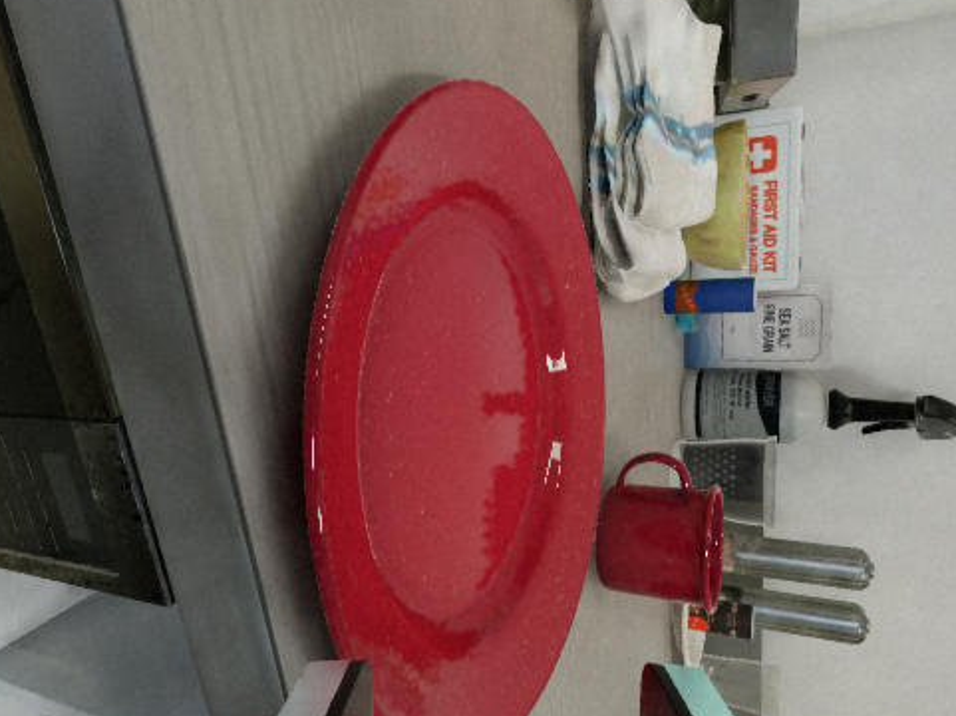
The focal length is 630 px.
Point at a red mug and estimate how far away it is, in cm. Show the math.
Pixel: (648, 543)
Endpoints: (648, 596), (680, 461)
Span in pixels = √((680 - 648)² + (596 - 461)²) = 139 px
Physical span ≈ 9.8 cm
Distance = focal length · physical span / span in pixels = 630 · 9.8 / 139 = 44.4 cm
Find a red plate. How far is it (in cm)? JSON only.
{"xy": [426, 299], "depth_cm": 23.7}
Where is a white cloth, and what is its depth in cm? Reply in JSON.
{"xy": [666, 24], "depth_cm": 39.2}
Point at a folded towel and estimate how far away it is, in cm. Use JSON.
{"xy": [642, 259], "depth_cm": 40.1}
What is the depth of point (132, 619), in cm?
50.0
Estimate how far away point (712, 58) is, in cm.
47.8
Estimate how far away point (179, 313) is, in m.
0.15
